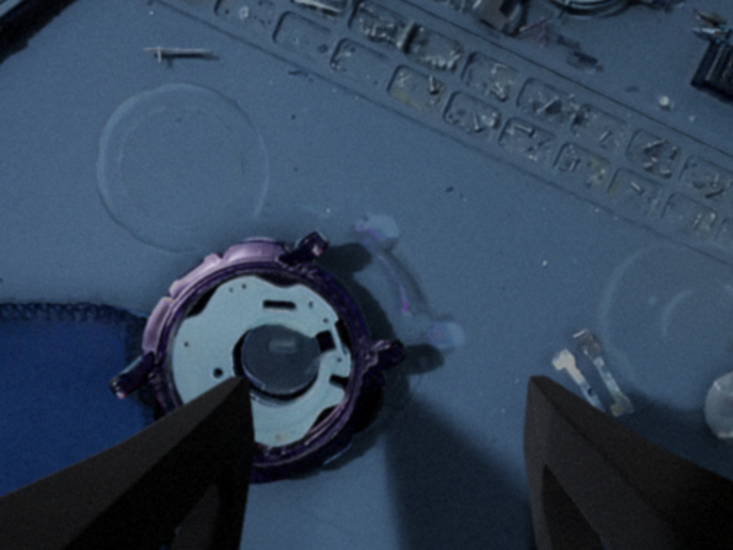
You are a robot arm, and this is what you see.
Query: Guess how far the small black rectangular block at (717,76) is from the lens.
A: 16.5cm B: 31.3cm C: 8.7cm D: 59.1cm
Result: A
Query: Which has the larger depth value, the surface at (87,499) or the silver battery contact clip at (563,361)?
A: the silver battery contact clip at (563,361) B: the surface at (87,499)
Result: A
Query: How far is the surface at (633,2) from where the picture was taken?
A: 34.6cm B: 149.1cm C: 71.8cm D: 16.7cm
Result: D
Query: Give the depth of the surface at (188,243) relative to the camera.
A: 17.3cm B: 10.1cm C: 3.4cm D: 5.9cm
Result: A
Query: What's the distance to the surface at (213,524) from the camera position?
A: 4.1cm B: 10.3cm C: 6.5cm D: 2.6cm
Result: B
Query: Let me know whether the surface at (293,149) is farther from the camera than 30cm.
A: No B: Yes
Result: A
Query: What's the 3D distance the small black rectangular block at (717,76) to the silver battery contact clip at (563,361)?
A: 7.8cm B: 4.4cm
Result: A
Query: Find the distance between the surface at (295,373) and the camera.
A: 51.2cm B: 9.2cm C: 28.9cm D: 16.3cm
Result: D
